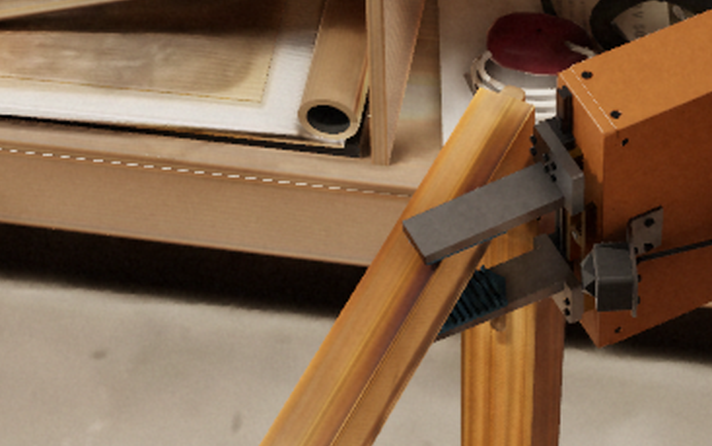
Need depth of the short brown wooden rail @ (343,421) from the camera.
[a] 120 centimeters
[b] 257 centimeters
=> [a] 120 centimeters
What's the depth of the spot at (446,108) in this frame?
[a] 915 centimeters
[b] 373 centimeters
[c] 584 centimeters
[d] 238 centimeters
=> [d] 238 centimeters
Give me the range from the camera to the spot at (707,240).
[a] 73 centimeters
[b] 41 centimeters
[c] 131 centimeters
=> [c] 131 centimeters
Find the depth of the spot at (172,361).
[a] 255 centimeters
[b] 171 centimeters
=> [a] 255 centimeters
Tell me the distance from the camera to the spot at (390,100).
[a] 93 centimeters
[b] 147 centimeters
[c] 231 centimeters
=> [c] 231 centimeters
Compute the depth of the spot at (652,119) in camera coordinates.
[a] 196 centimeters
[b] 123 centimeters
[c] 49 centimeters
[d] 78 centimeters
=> [b] 123 centimeters
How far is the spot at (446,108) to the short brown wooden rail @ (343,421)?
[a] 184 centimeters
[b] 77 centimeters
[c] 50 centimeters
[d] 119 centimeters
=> [d] 119 centimeters
